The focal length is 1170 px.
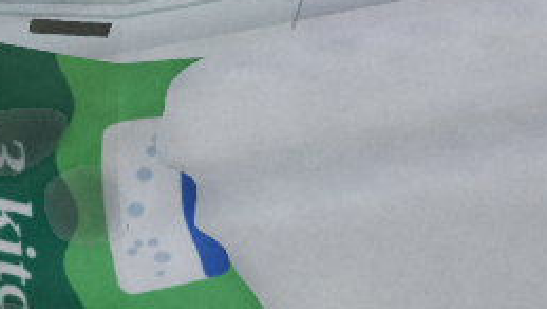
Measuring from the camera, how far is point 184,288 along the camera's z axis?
179mm

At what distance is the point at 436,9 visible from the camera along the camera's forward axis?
6.61 inches

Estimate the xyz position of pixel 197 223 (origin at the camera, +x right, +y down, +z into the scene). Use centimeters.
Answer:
(-1.2, 1.1, 17.9)

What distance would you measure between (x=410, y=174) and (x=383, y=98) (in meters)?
0.014

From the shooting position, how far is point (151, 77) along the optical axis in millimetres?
166

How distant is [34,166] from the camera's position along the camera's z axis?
0.563ft

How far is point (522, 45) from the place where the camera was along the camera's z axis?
0.166 meters

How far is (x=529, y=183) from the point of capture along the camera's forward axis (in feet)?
0.580

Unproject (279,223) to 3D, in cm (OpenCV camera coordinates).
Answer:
(0.1, 1.1, 17.9)

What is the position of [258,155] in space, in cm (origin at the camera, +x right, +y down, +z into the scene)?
(-0.2, 0.0, 17.5)

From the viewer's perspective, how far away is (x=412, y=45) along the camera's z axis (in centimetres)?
16.6

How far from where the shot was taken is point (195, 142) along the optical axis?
172mm

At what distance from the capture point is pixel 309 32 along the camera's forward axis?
0.169m

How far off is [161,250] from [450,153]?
0.046 metres
